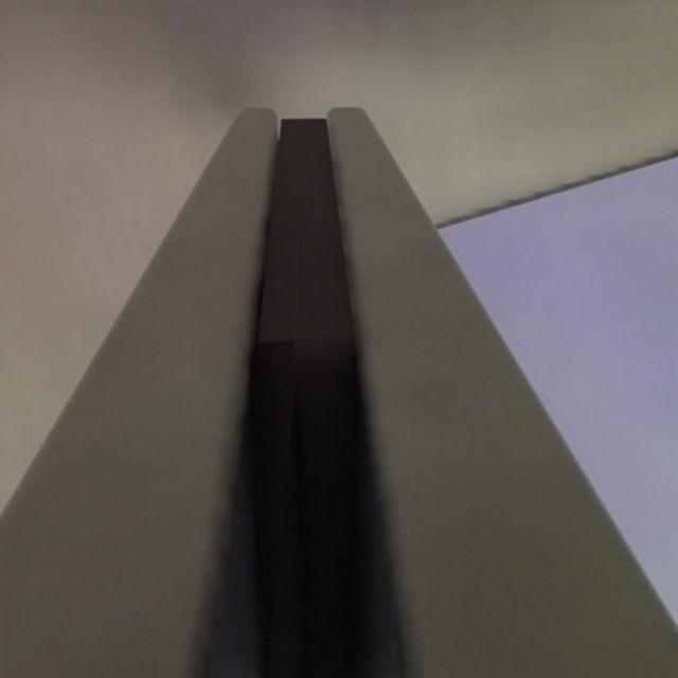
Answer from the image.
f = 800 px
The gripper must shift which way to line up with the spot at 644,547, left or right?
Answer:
Right
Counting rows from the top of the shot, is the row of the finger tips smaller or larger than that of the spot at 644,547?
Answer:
Smaller
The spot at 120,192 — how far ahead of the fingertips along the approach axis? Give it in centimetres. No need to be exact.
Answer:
Approx. 7 centimetres
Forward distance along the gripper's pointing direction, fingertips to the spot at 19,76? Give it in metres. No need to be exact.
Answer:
Approx. 0.07 metres
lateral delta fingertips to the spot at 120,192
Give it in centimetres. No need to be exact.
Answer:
Left by 4 centimetres
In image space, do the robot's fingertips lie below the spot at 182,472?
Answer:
No
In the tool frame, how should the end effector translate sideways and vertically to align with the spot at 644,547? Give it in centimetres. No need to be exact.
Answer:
Right by 8 centimetres; down by 11 centimetres
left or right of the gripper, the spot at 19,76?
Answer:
Left
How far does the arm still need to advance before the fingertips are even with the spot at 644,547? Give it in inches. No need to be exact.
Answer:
Approx. 3 inches
